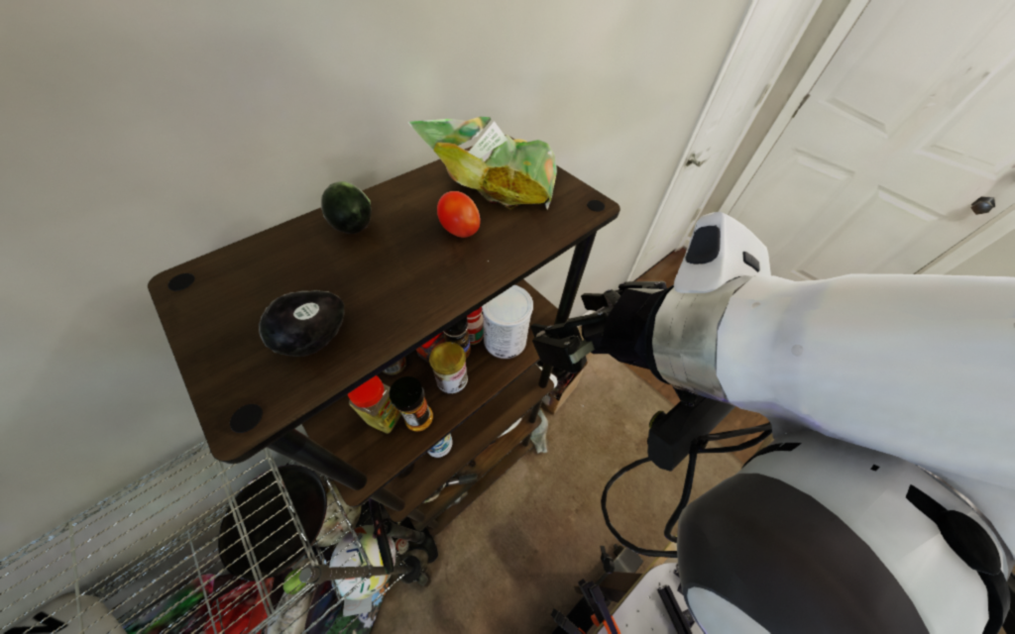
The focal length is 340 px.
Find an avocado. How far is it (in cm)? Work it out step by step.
Pixel: (347, 204)
Edge pixels: (330, 224), (362, 191)
Apparent size = sqrt((362 - 330)^2 + (224 - 191)^2) = 46 px
Actual size: about 6.1 cm
Depth = focal length * actual size / apparent size = 340 * 6.1 / 46 = 45.1 cm
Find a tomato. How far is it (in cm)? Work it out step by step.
Pixel: (449, 208)
Edge pixels: (441, 197), (476, 231)
Apparent size = sqrt((476 - 441)^2 + (231 - 197)^2) = 49 px
Actual size: about 6.5 cm
Depth = focal length * actual size / apparent size = 340 * 6.5 / 49 = 45.1 cm
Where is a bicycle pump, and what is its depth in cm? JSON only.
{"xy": [407, 542], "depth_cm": 138.6}
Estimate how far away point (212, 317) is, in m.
0.40
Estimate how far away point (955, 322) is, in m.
0.13
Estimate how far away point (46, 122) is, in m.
0.38
